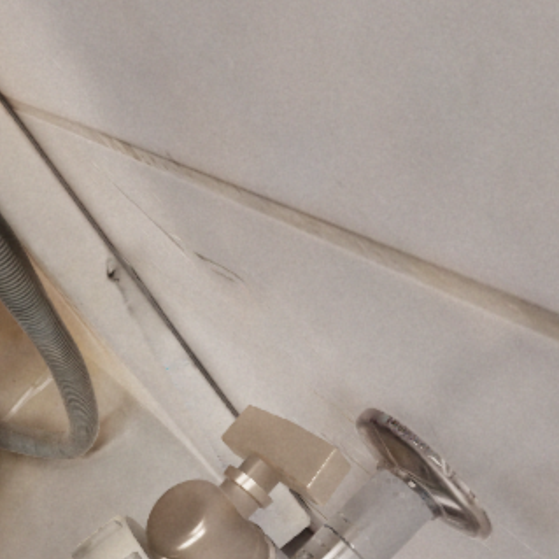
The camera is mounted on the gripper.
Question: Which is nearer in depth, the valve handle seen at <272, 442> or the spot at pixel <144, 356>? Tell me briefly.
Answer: the valve handle seen at <272, 442>

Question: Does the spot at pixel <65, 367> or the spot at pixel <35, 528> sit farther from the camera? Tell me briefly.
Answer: The spot at pixel <35, 528> sits farther back.

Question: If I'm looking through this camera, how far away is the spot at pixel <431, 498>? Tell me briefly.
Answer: Its depth is about 220 mm.

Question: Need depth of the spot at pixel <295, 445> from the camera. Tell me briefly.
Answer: It's about 189 mm away.

